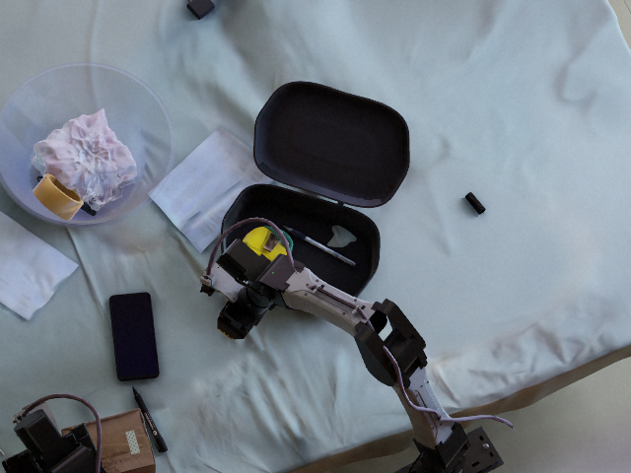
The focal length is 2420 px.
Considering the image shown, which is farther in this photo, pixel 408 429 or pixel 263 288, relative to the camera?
pixel 408 429

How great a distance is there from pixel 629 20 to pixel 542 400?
0.932m

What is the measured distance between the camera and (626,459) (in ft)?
16.318

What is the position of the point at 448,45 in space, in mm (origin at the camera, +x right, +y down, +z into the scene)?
(262, -377, 4774)

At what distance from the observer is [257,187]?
4549mm

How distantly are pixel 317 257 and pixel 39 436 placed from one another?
89.8cm

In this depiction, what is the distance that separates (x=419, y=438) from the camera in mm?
4260

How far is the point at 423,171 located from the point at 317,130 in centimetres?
24.1

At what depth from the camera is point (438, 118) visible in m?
4.701

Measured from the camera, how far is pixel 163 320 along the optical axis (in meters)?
4.496

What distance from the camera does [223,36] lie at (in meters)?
4.748

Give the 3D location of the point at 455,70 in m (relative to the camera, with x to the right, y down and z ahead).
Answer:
(0.276, -0.326, 4.746)

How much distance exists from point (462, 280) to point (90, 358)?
2.353 ft

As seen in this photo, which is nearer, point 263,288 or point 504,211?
point 263,288

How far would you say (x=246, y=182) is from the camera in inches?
181.83

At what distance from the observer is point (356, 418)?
14.589 feet
